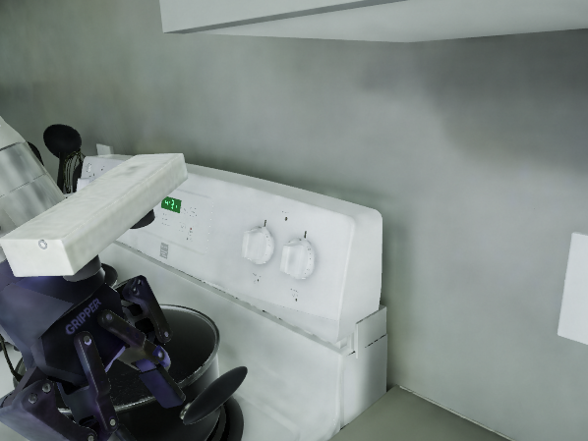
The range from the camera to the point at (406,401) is 642 millimetres.
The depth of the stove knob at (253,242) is 626 millimetres.
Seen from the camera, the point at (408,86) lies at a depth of 560 millimetres.
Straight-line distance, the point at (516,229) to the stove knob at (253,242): 315 millimetres.
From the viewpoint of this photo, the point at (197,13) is 307 millimetres away.
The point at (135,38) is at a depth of 962 millimetres.
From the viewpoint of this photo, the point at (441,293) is 592 millimetres away.
